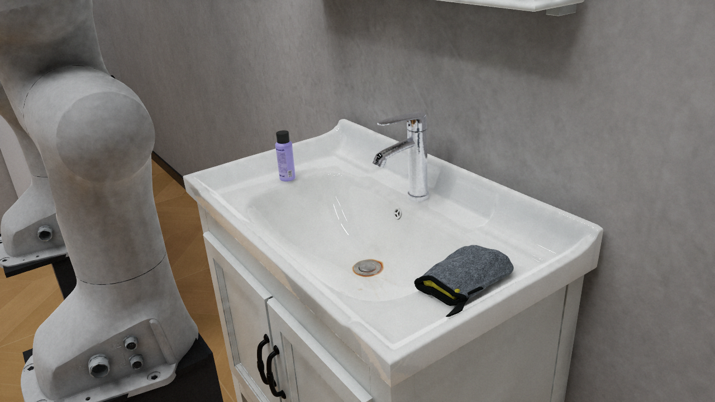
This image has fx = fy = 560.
- How much is the distance from the point at (x=272, y=251) to the point at (x=156, y=387)? Use metres. Number only.
= 0.362
- Report the point-to-point distance between the purple shampoo bottle at (x=287, y=148) and the tap lever at (x=414, y=121). Use metres. Number only.
= 0.332
- what is distance of the vanity cabinet door at (x=311, y=365) to the camera
Use metres. Number only.
= 1.023
- Estimate how far from the lens the point at (x=330, y=4) is. Use metres. Number only.
= 1.438
- nearer the camera? the dark gray cloth at (x=466, y=262) or the tap lever at (x=414, y=121)
= dark gray cloth
- Is the separation between the point at (x=272, y=251) and the camera under 0.72m?
= no
- The point at (x=284, y=105) — depth? Use metres. Number only.
= 1.826
- If I'm looking through this camera, how far away is the purple shampoo bottle at (x=287, y=148)? Use metres. Number only.
= 1.320
